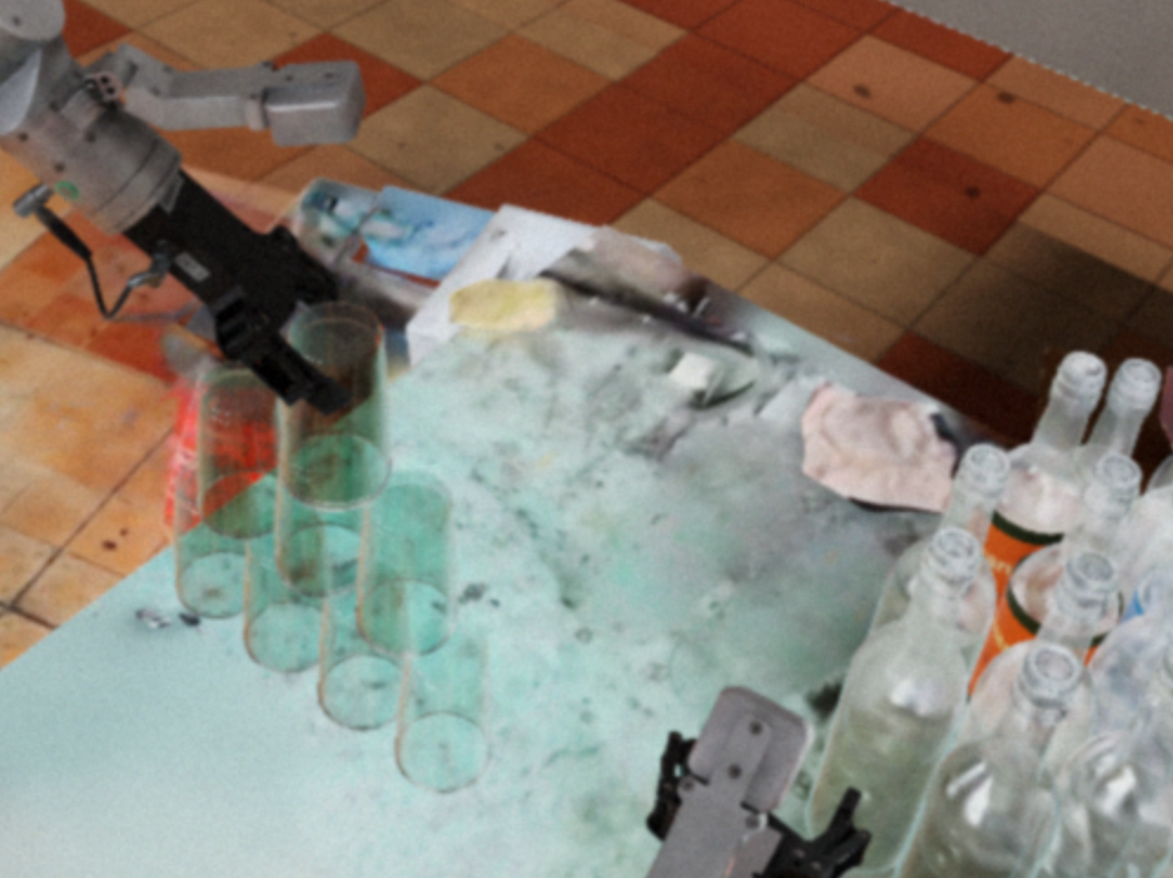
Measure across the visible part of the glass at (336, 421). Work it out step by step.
Actual size ≈ 12.4 cm
Opposite edges: (336, 302), (336, 511)
Apparent size = 511 − 302 = 209 px
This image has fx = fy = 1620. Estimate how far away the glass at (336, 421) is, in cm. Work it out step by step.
Distance from the camera = focal length × actual size / apparent size = 1620 × 12.4 / 209 = 96.1 cm
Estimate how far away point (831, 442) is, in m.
1.336
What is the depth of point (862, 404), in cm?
136.8
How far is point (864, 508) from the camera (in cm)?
128.9
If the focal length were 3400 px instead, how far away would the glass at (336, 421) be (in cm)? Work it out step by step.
Distance from the camera = focal length × actual size / apparent size = 3400 × 12.4 / 209 = 201.7 cm
